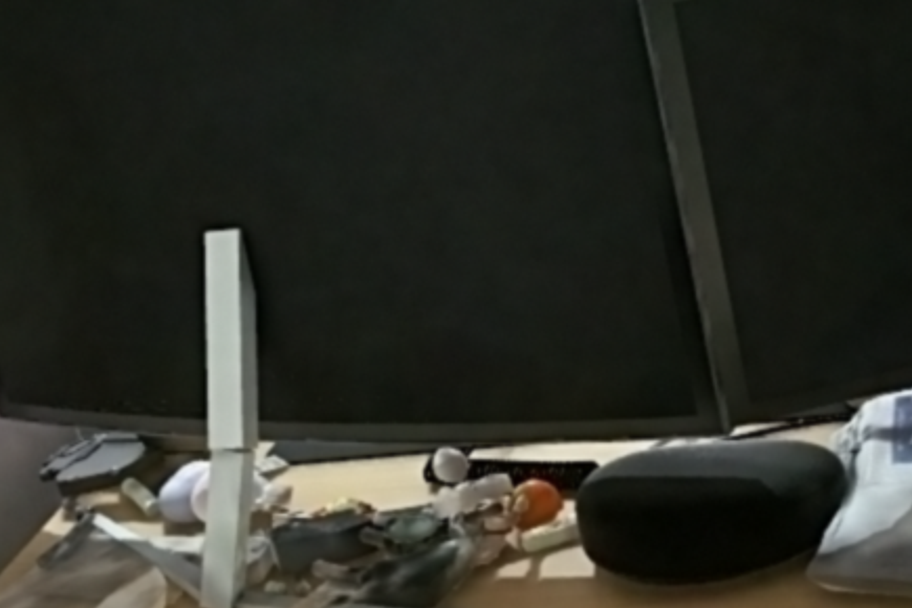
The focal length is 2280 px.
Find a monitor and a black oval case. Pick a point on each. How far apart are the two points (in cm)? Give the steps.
Monitor: at (495, 254), depth ≈ 164.3 cm
Black oval case: at (688, 516), depth ≈ 158.3 cm
Gap in the image plane ≈ 22.0 cm
Depth gap = 164.3 - 158.3 = 6.0 cm
Straight-line distance = √(gap in the image plane² + depth gap²) = √(22.0² + 6.0²) = 22.8 cm
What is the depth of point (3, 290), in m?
1.97
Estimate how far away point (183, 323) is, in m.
1.81
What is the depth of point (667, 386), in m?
1.64
